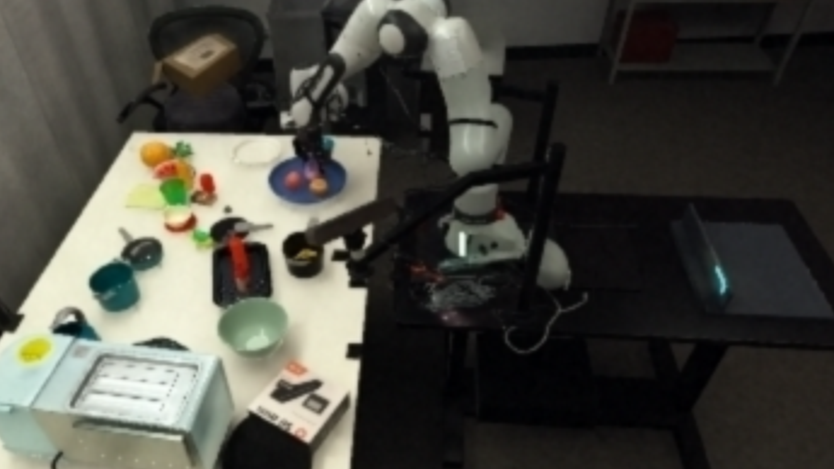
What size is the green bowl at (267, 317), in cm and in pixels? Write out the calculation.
Real size ≈ 16.0 cm
Edge pixels: (218, 328), (285, 328)
Size in pixels = 285 - 218 = 67 px
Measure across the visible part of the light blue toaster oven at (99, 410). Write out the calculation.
Real size ≈ 24.0 cm
Edge pixels: (93, 461), (107, 343)
Size in pixels = sqrt((107 - 93)^2 + (461 - 343)^2) = 119 px
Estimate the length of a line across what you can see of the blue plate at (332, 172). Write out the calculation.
Real size ≈ 24.8 cm
Edge pixels: (268, 179), (345, 184)
Size in pixels = sqrt((345 - 268)^2 + (184 - 179)^2) = 77 px
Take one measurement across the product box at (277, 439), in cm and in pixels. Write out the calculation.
Real size ≈ 16.7 cm
Edge pixels: (243, 420), (311, 458)
Size in pixels = sqrt((311 - 243)^2 + (458 - 420)^2) = 78 px
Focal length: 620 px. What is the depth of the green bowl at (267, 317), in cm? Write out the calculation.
Depth = focal length * real size / size in pixels = 620 * 16.0 / 67 = 148.1 cm
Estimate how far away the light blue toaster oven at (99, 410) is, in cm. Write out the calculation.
Depth = focal length * real size / size in pixels = 620 * 24.0 / 119 = 125.0 cm
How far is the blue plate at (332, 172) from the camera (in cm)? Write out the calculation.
Depth = focal length * real size / size in pixels = 620 * 24.8 / 77 = 199.7 cm
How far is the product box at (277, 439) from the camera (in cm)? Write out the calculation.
Depth = focal length * real size / size in pixels = 620 * 16.7 / 78 = 132.7 cm
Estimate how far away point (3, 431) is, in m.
1.24
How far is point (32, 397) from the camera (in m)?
1.17
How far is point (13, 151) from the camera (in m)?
1.93
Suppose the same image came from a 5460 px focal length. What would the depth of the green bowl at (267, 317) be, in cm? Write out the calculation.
Depth = focal length * real size / size in pixels = 5460 * 16.0 / 67 = 1303.9 cm
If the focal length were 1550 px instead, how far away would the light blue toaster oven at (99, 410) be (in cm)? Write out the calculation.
Depth = focal length * real size / size in pixels = 1550 * 24.0 / 119 = 312.6 cm
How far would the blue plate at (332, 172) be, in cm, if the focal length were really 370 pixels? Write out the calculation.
Depth = focal length * real size / size in pixels = 370 * 24.8 / 77 = 119.2 cm
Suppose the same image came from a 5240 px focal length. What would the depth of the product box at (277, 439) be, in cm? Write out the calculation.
Depth = focal length * real size / size in pixels = 5240 * 16.7 / 78 = 1121.9 cm
